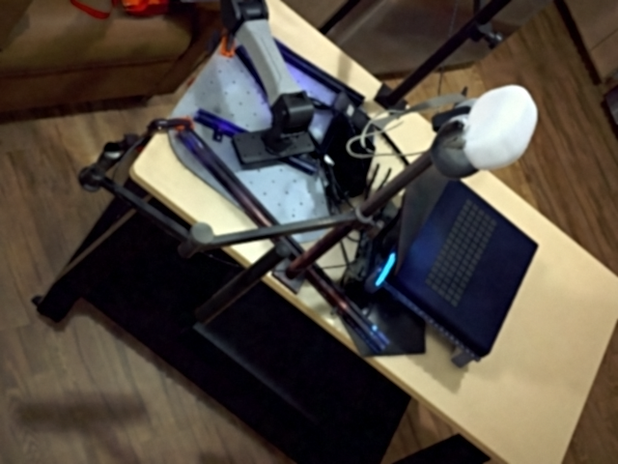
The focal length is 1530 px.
Guess how far the laptop stand at 463,357 is from the lens. (in feet)
=> 11.3 feet
depth of the point at 501,287
(in feet)
=> 11.5 feet
If I'm looking through this camera, how far away is the point at 426,178 (feet)?
=> 10.8 feet
Say the depth of the point at 431,315. (in feet)
=> 11.1 feet
What's the distance to the point at 191,27 from the camera position (feet)?
=> 12.8 feet
